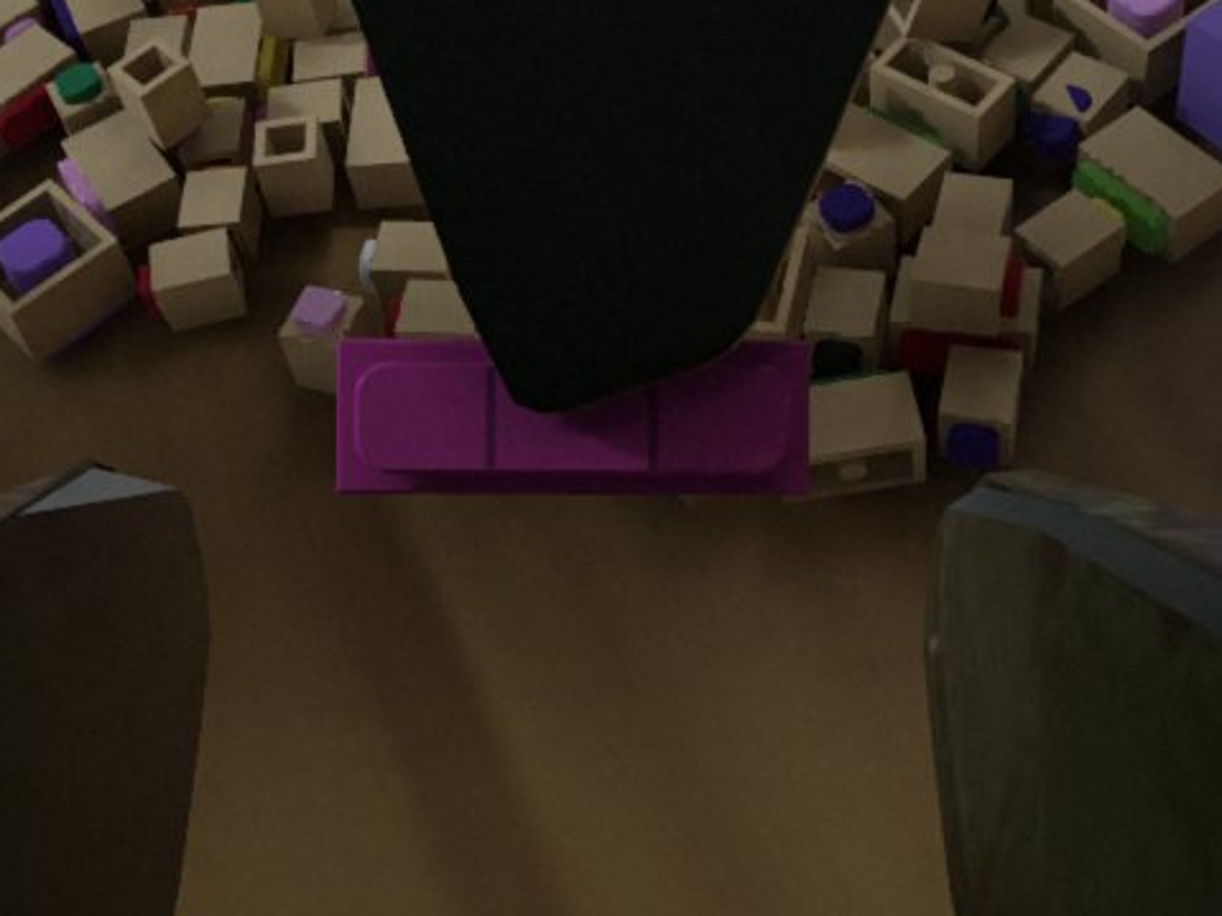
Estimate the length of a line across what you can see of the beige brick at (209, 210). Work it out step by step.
Physical size: about 1.0 cm
Opposite edges: (181, 207), (259, 217)
Apparent size = sqrt((259 - 181)^2 + (217 - 207)^2) = 79 px
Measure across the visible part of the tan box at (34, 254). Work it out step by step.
Physical size: about 1.9 cm
Opposite edges: (4, 209), (88, 334)
Apparent size = sqrt((88 - 4)^2 + (334 - 209)^2) = 151 px
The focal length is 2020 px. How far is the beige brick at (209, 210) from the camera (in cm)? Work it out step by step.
Depth = focal length * physical size / apparent size = 2020 * 1.0 / 79 = 25.6 cm
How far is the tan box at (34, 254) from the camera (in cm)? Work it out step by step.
Depth = focal length * physical size / apparent size = 2020 * 1.9 / 151 = 25.4 cm
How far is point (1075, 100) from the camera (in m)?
0.242
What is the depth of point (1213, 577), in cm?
5.9
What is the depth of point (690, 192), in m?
0.095
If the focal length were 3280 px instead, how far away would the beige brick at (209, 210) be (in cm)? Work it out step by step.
Depth = focal length * physical size / apparent size = 3280 * 1.0 / 79 = 41.5 cm
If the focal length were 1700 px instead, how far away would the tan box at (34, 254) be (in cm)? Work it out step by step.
Depth = focal length * physical size / apparent size = 1700 * 1.9 / 151 = 21.4 cm
